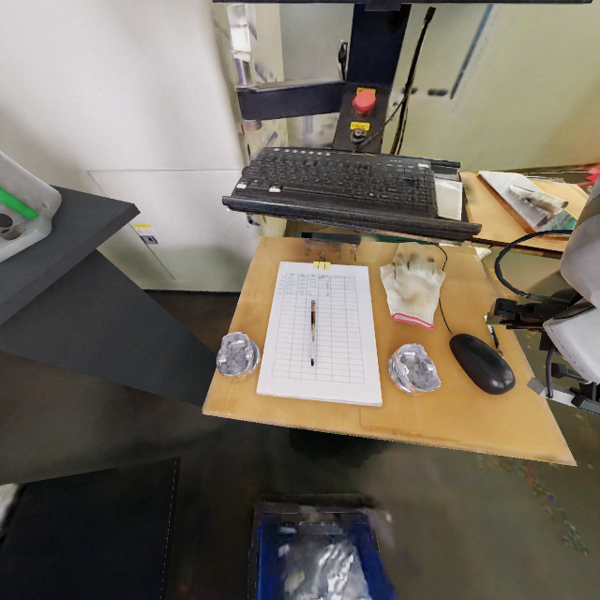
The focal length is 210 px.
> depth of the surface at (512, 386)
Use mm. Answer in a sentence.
The surface at (512, 386) has a depth from the camera of 337 millimetres.
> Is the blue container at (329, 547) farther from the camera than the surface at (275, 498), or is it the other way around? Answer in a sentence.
Out of the blue container at (329, 547) and the surface at (275, 498), the one further from the camera is the surface at (275, 498).
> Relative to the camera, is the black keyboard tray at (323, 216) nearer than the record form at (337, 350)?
yes
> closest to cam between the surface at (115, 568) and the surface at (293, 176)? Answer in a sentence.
Depth-wise, of the surface at (115, 568) and the surface at (293, 176), the nearer is the surface at (293, 176).
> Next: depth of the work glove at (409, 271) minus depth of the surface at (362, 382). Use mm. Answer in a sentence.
The work glove at (409, 271) is farther from the camera than the surface at (362, 382) by 107 millimetres.
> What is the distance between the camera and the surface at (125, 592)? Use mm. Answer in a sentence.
The camera is separated from the surface at (125, 592) by 433 millimetres.
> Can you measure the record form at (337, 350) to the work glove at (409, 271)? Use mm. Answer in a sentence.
From the record form at (337, 350) to the work glove at (409, 271) it is 246 millimetres.
